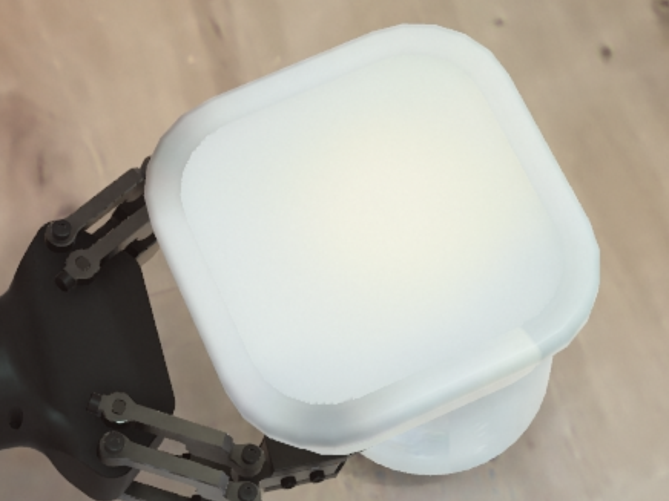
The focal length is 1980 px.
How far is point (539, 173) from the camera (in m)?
0.608
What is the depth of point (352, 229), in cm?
60.3
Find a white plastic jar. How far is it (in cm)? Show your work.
Pixel: (346, 203)
Edges: (204, 344), (567, 181)
Size in pixels = sqrt((567 - 204)^2 + (344 - 181)^2) = 398 px
Physical size ≈ 12.1 cm
Depth = focal length * physical size / size in pixels = 1980 * 12.1 / 398 = 60.2 cm
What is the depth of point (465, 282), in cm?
59.5
